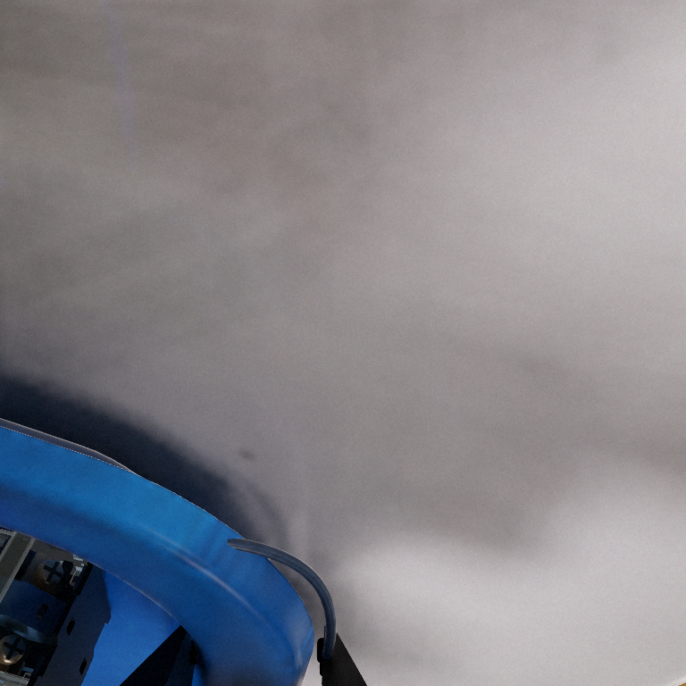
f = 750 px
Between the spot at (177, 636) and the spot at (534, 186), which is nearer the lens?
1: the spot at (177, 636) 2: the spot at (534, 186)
2: the spot at (534, 186)
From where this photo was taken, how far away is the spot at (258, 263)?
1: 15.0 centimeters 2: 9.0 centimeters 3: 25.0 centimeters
2: 9.0 centimeters
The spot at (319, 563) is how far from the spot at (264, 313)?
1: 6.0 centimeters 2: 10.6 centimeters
1: 6.0 centimeters
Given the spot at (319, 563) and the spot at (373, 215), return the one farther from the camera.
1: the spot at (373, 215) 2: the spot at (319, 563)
2: the spot at (319, 563)
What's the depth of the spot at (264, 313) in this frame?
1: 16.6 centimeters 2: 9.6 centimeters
2: 9.6 centimeters
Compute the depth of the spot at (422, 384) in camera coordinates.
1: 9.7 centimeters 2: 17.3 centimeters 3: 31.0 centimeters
1: 9.7 centimeters
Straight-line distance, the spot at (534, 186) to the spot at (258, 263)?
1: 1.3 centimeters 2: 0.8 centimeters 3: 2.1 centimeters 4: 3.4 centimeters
4: 3.4 centimeters
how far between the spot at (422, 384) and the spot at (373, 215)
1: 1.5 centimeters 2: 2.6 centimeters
2: 2.6 centimeters
